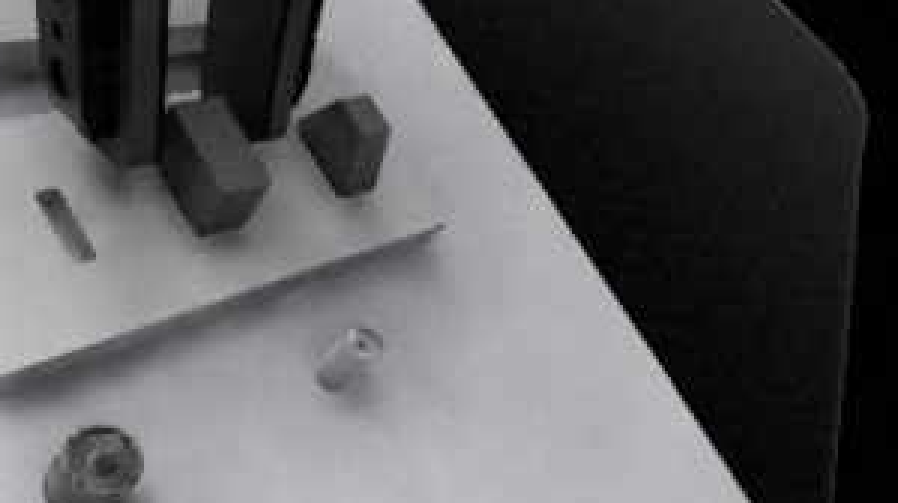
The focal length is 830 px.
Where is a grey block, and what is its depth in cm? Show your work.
Location: (211, 190)
Opposite edges: (170, 103), (244, 224)
Size in pixels = √((244 − 170)² + (224 − 103)²) = 142 px
True size ≈ 2.7 cm
Distance from the camera = focal length × true size ÷ size in pixels = 830 × 2.7 ÷ 142 = 15.8 cm
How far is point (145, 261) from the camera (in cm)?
15.7
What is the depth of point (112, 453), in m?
0.125
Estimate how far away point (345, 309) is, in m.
0.188
